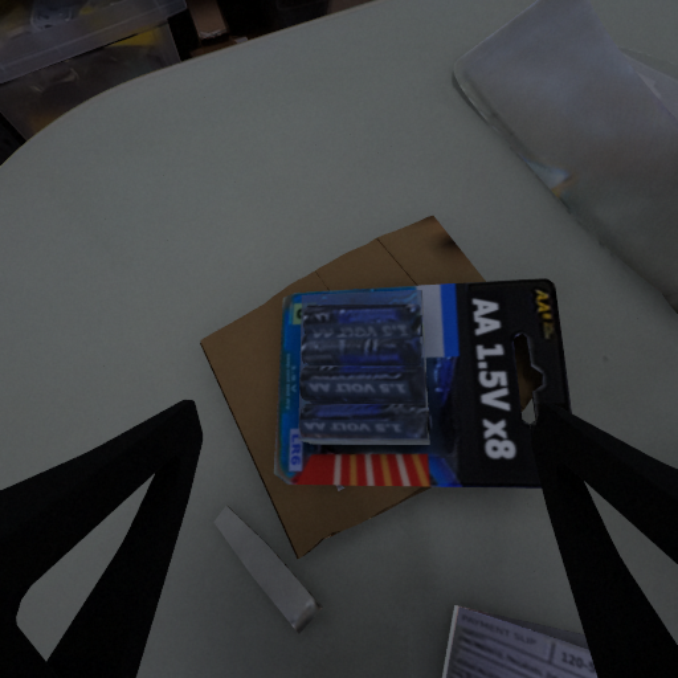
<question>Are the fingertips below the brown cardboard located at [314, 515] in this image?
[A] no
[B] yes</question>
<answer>A</answer>
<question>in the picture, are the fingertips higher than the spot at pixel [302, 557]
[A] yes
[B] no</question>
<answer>A</answer>
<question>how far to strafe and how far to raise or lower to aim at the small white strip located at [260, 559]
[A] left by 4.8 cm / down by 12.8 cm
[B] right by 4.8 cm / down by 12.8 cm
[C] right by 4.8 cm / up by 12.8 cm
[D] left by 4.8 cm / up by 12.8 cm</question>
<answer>A</answer>
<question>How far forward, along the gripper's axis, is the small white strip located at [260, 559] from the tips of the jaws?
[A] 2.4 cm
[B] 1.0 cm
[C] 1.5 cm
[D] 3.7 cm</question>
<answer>D</answer>
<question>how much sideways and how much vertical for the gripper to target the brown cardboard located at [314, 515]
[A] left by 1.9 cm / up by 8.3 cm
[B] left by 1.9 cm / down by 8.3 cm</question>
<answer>B</answer>
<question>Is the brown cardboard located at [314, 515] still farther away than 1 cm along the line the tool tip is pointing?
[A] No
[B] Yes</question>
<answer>B</answer>
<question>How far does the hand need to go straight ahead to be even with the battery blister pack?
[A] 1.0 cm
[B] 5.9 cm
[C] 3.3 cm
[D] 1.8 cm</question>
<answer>B</answer>
